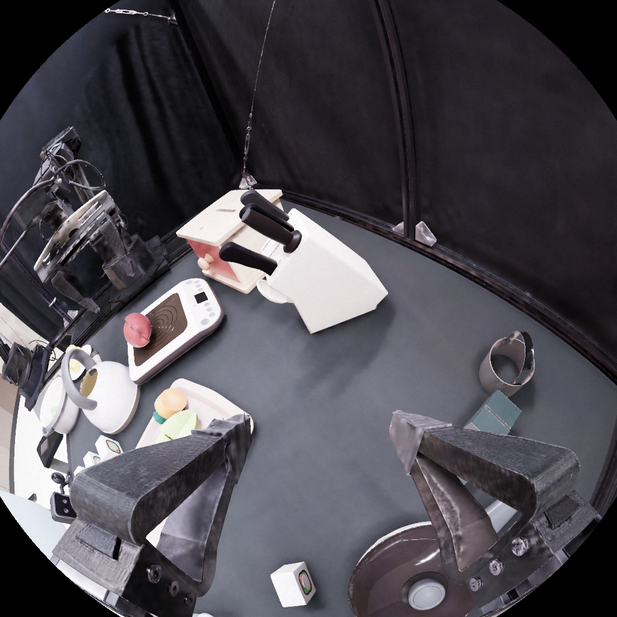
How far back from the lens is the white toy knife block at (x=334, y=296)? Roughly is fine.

0.27 metres.

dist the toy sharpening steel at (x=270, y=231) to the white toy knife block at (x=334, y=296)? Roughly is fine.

0.11 metres.

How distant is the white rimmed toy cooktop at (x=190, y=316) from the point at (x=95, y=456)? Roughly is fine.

0.28 metres.

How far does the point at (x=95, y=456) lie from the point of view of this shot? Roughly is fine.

0.23 metres.

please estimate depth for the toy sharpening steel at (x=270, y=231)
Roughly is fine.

0.20 metres.

